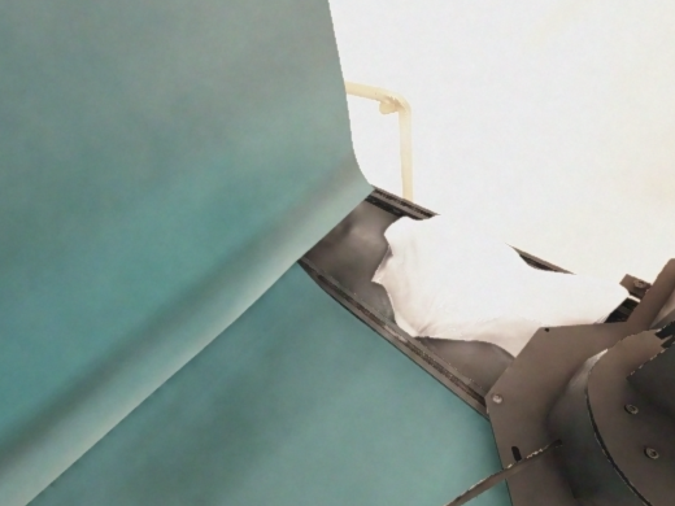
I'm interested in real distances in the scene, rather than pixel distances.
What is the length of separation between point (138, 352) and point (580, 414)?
1.366 feet

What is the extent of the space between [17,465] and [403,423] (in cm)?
41.3

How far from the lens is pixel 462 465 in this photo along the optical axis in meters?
0.294

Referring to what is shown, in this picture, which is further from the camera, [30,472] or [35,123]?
[30,472]

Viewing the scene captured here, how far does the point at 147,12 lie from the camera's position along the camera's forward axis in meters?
0.240

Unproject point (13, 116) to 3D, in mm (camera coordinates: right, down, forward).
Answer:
(-227, -96, 210)

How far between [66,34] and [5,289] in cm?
20.8

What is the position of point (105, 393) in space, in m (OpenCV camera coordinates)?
(-0.274, 0.165, 0.357)

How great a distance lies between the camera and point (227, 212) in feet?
1.224

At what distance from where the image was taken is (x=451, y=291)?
35.6cm

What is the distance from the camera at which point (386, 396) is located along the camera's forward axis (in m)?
0.339

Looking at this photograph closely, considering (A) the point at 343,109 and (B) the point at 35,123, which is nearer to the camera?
(B) the point at 35,123

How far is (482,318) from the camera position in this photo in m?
0.360

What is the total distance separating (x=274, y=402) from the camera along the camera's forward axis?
0.353 meters

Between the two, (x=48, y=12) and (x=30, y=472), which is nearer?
(x=48, y=12)

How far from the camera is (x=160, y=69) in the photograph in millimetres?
262

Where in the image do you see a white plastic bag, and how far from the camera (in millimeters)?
(431, 273), 368 millimeters

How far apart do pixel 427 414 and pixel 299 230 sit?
0.267m
